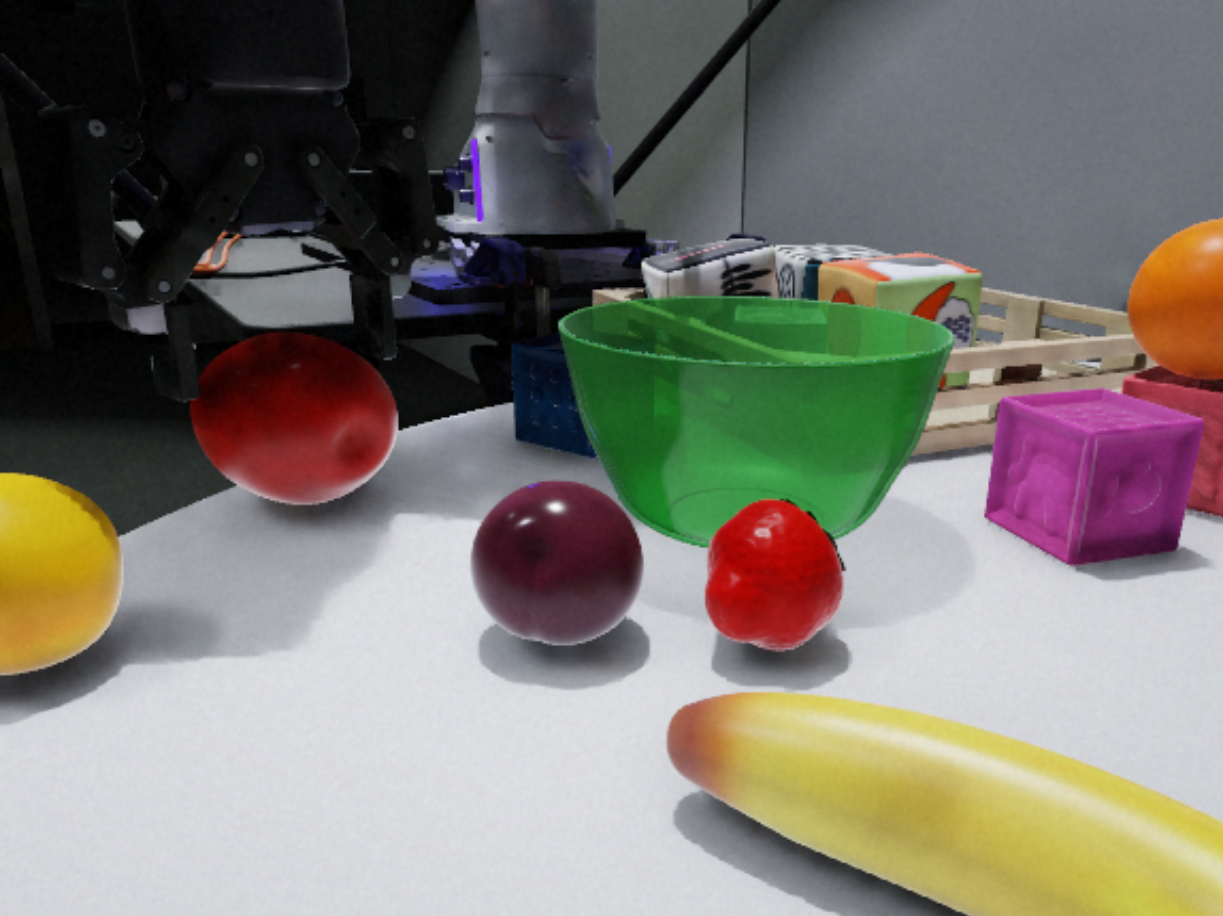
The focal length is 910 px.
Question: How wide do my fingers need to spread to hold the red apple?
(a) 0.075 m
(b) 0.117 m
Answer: (a) 0.075 m

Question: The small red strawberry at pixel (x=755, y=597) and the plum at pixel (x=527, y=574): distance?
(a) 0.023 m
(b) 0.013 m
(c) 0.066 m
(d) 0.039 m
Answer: (c) 0.066 m

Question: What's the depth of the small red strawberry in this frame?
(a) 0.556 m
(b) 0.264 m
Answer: (b) 0.264 m

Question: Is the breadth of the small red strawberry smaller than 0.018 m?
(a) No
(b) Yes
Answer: (a) No

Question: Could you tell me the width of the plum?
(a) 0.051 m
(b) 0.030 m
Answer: (a) 0.051 m

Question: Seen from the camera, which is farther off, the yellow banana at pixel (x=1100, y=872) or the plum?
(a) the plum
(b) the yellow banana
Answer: (a) the plum

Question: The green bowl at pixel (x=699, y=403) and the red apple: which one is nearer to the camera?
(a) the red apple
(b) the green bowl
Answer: (b) the green bowl

